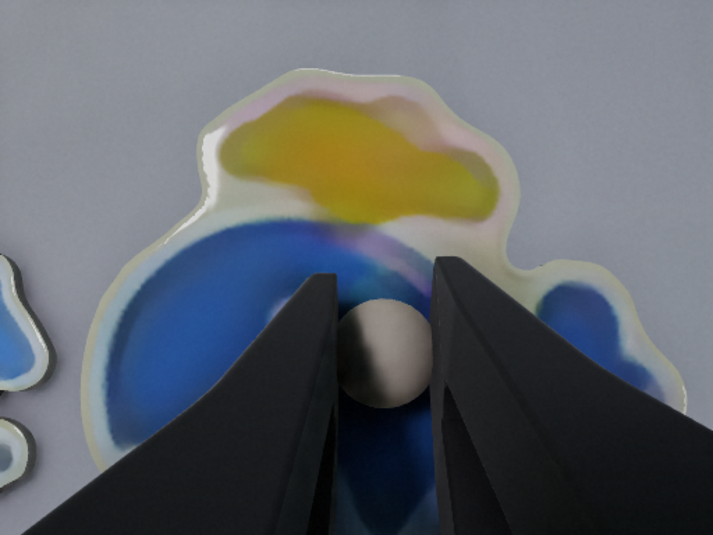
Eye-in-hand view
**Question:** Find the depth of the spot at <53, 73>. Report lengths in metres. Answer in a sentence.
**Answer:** Along the camera's viewing axis, the spot at <53, 73> is 0.174 m out.

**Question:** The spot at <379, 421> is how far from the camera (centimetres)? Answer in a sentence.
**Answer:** The camera sees the spot at <379, 421> at a depth of 9.1 cm.

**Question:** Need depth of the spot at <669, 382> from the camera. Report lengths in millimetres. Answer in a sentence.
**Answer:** The depth of the spot at <669, 382> is 91 mm.

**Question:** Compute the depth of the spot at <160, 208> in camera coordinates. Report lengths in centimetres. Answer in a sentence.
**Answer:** Along the camera's viewing axis, the spot at <160, 208> is 16.7 cm out.

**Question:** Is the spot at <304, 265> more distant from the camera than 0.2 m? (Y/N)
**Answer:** N

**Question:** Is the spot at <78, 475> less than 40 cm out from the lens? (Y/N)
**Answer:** Y

